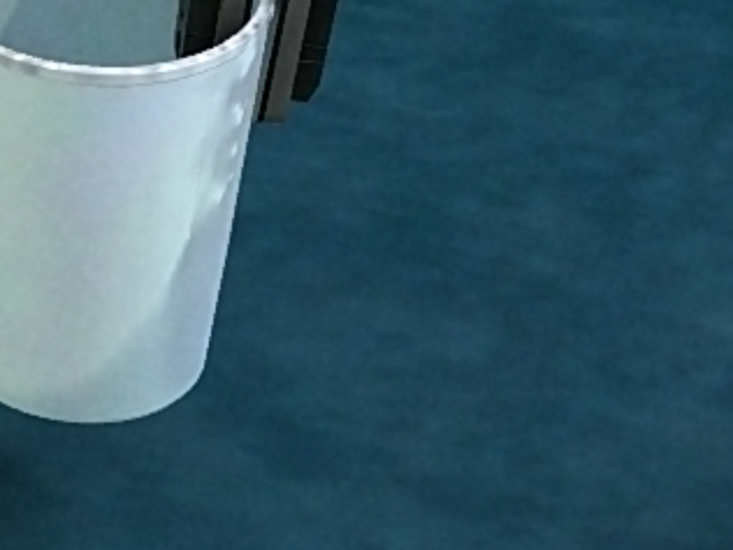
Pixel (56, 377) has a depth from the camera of 1.32 m.
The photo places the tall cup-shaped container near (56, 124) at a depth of 1.28 m.
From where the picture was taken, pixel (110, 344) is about 1.32 m away.
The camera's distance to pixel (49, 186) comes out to 1.29 m.
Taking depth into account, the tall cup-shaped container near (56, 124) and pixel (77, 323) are 0.06 m apart.
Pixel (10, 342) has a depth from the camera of 1.32 m.
